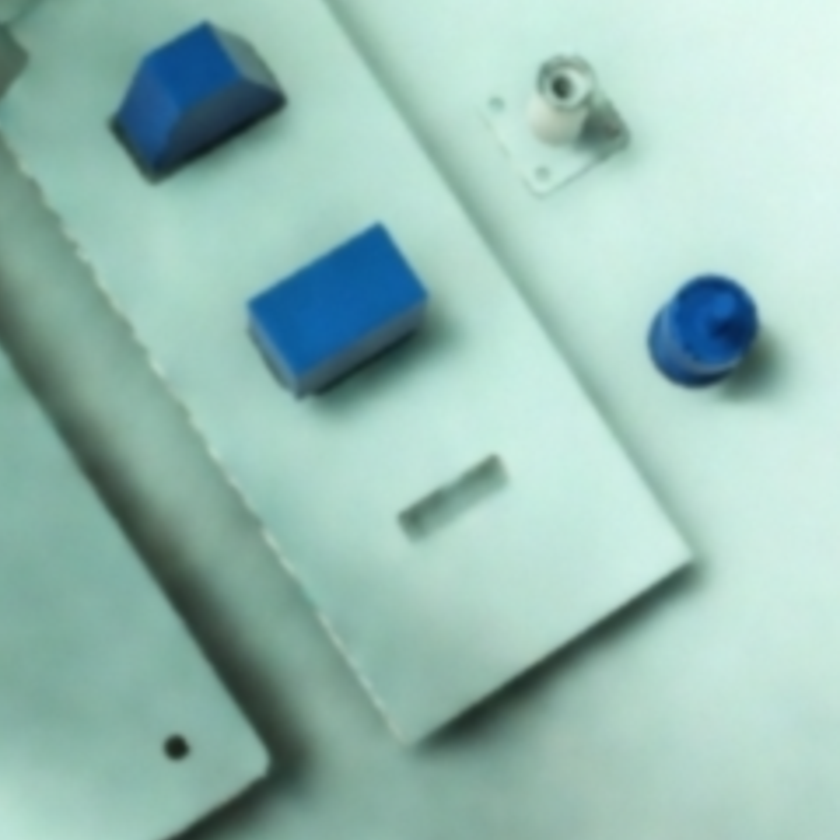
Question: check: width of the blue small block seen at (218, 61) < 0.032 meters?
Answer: yes

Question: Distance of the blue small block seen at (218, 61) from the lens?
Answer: around 0.264 meters

